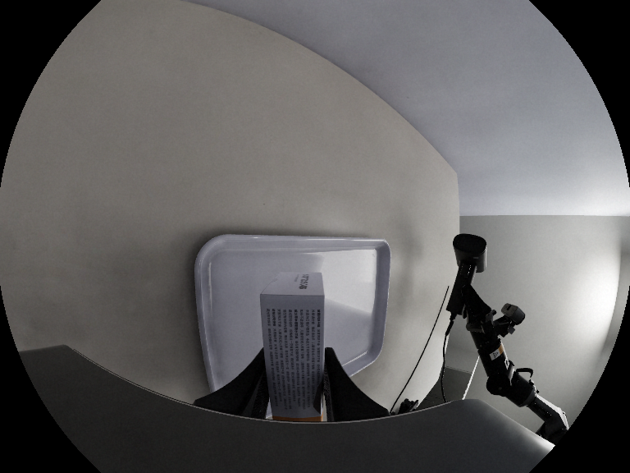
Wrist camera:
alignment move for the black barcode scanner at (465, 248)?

Go 30.1 centimeters right and 1.3 centimeters up.

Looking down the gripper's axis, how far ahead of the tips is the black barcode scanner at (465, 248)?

It's 23.2 centimeters.

